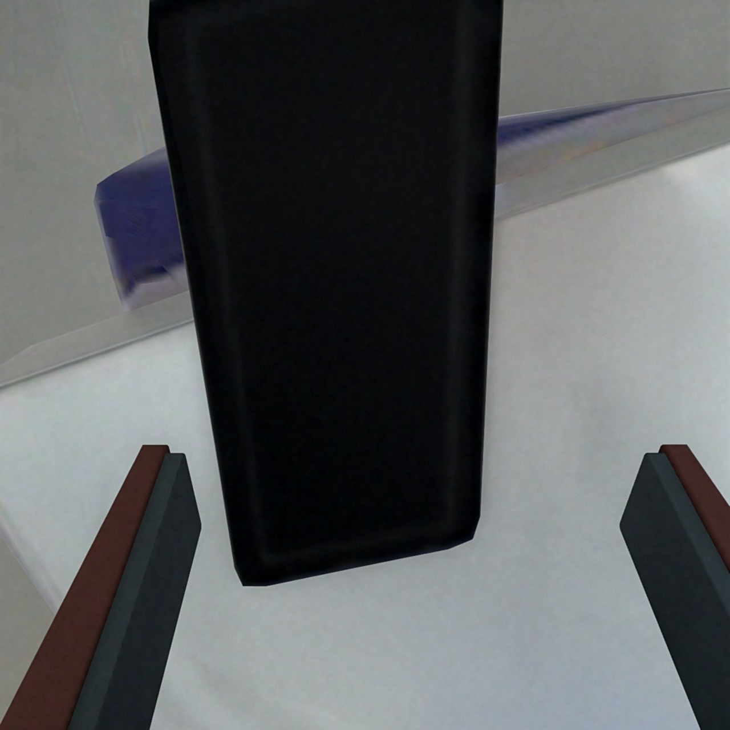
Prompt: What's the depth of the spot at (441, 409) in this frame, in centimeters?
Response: The camera is 14.8 cm from the spot at (441, 409).

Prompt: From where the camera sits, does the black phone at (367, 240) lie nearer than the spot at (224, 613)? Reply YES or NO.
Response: YES

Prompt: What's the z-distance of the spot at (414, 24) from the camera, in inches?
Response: 4.7 in, roughly.

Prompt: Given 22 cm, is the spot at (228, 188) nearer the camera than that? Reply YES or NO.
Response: YES

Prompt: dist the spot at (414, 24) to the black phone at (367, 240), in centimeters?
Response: It comes to 4.1 cm.

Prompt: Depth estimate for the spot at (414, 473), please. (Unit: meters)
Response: About 0.153 m from the camera.

